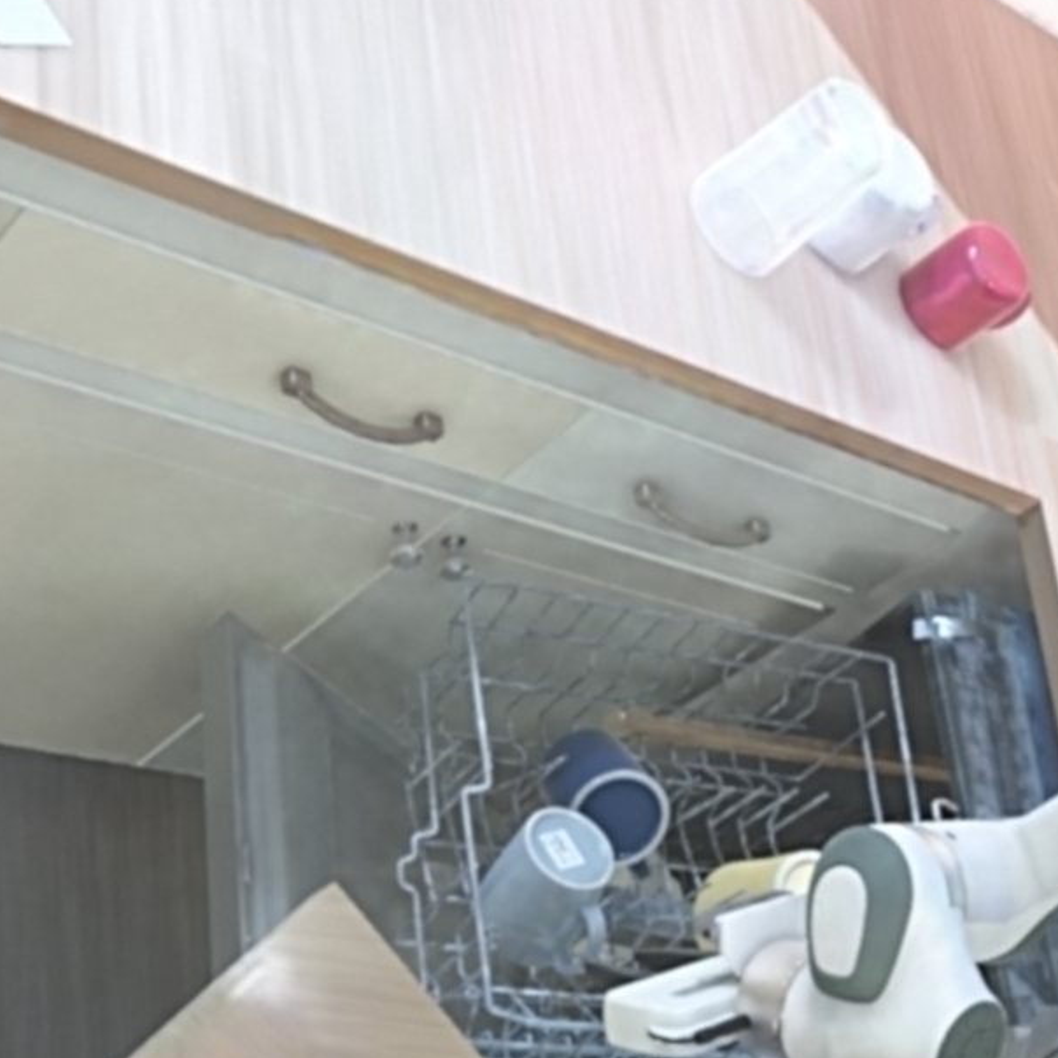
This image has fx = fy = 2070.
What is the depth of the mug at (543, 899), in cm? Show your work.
Actual size ≈ 12.4 cm
Opposite edges: (536, 966), (553, 807)
Size in the image = √((553 − 536)² + (966 − 807)²) = 160 px
Depth = focal length × actual size ÷ size in the image = 2070 × 12.4 ÷ 160 = 160.4 cm
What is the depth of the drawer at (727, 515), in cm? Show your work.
Actual size ≈ 7.9 cm
Opposite edges: (718, 548), (744, 460)
Size in the image = √((744 − 718)² + (548 − 460)²) = 92 px
Depth = focal length × actual size ÷ size in the image = 2070 × 7.9 ÷ 92 = 177.8 cm
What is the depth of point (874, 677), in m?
1.872
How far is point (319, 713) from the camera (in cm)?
173.4
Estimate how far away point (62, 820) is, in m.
2.061
